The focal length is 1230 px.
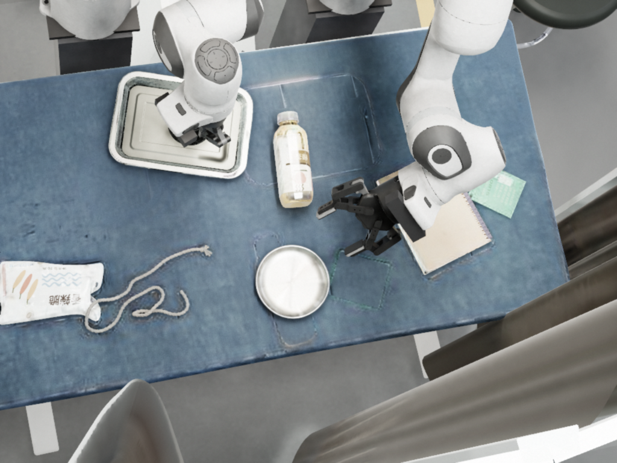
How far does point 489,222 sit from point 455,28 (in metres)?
0.625

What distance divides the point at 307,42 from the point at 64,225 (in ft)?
2.148

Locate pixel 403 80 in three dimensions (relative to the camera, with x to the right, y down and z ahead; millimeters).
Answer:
(186, -296, 2399)

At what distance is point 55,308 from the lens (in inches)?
85.22

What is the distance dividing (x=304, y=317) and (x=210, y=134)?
38.1cm

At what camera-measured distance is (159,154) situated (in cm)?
227.9

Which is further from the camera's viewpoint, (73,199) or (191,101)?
(73,199)

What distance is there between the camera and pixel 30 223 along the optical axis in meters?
2.209

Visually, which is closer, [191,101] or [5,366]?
[191,101]

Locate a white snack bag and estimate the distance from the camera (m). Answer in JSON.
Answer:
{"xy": [70, 286], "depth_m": 2.174}

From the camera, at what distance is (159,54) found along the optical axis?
1.972 meters

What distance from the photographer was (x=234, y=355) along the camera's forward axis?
2.216 m

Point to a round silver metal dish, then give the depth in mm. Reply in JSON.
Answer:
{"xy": [287, 291], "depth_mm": 2259}

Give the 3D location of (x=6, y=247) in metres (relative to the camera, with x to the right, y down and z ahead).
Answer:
(-0.539, 0.029, 2.192)

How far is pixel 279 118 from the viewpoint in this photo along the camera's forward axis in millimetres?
2292

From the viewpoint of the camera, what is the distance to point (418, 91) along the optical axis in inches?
80.14

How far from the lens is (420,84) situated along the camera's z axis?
203.9 centimetres

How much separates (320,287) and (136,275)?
0.339 meters

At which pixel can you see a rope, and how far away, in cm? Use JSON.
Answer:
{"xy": [148, 311], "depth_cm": 219.5}
